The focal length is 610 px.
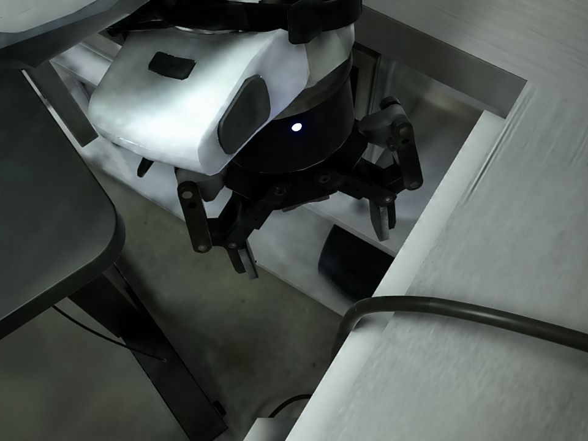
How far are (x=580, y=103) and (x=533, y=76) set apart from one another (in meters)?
0.033

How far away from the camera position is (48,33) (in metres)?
0.192

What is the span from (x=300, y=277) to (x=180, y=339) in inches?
11.07

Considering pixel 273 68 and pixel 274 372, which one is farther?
pixel 274 372

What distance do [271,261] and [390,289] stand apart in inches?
32.96

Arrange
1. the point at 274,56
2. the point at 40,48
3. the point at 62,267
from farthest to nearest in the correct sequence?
1. the point at 62,267
2. the point at 274,56
3. the point at 40,48

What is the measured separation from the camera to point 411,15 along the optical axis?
0.406m

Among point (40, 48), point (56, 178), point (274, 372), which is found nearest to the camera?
point (40, 48)

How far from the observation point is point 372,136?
34.4 centimetres

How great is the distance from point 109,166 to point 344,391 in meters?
1.059

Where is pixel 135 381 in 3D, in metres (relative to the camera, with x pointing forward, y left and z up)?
(1.216, 0.315, -0.320)

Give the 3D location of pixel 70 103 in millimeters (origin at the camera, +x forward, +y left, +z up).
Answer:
(534, 194, 101)

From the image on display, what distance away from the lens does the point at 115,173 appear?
129.2 cm

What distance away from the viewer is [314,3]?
0.775 feet

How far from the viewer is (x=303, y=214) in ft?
4.078

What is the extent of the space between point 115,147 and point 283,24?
3.768 feet

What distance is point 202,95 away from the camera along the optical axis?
9.19 inches

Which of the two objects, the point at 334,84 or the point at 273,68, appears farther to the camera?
the point at 334,84

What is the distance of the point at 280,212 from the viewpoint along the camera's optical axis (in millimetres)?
1246

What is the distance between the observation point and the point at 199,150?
0.228 metres

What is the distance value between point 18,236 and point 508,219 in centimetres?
26.8

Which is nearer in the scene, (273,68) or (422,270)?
(273,68)

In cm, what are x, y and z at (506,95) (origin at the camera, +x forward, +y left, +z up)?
(40.4, -14.1, 8.2)
